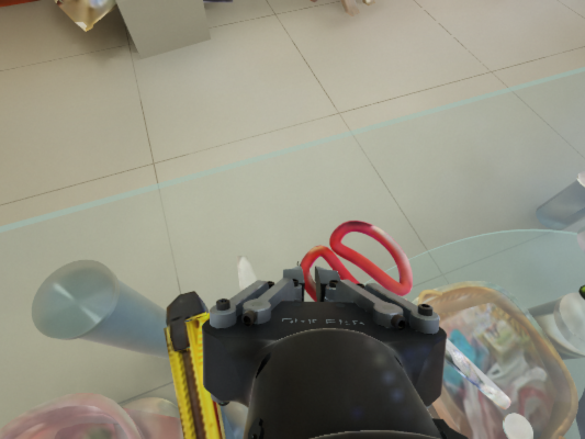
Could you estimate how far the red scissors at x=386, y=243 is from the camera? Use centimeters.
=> 23.4
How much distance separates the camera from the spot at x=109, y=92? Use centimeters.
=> 100.9
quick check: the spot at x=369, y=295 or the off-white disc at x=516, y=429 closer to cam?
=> spot at x=369, y=295
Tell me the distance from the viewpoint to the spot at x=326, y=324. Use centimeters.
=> 11.9
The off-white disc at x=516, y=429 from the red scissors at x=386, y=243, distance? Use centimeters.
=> 15.7
